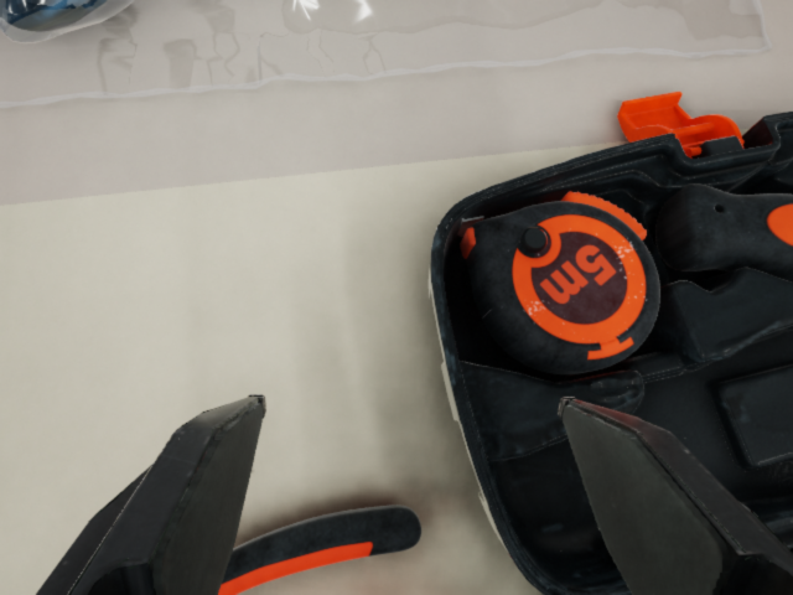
Question: The spot at (294, 464) — left of the gripper or not?
Answer: Yes

Question: In the wrist view, how should the gripper be shifted to sit in line with the spot at (781, 458), in inches?
Answer: Right 5.1 in, down 1.7 in

Question: Quick check: fingertips to the spot at (514, 123), along the approach axis, how far, in inches?
Answer: 4.8 in

Question: find the forward offset of the spot at (781, 458) from the fingertips along the tool axis
In inches, please.
Answer: 1.0 in

Question: Measured only along the gripper's pointing direction, how far away from the fingertips is the spot at (294, 464), in inches?
Answer: 1.5 in

Question: Operator question: how far should I jog the arm left/right and up/down to center on the spot at (514, 123), in inches?
Answer: Right 2.2 in, up 2.6 in

